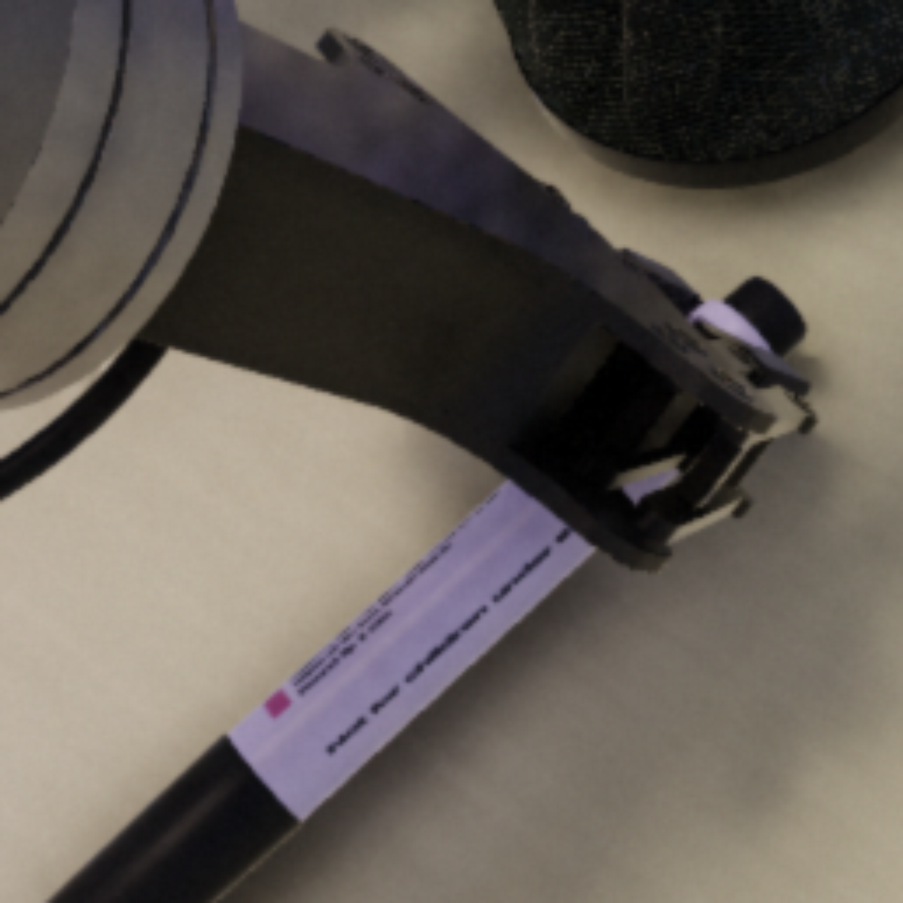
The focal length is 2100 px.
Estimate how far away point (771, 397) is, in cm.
28.4
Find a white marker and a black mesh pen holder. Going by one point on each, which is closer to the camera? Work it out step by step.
White marker: pixel (341, 705), depth ≈ 30.7 cm
Black mesh pen holder: pixel (841, 113), depth ≈ 36.9 cm
Depths: 30.7 < 36.9
Closer to the camera: white marker
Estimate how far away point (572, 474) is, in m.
0.261
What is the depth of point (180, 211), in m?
0.193
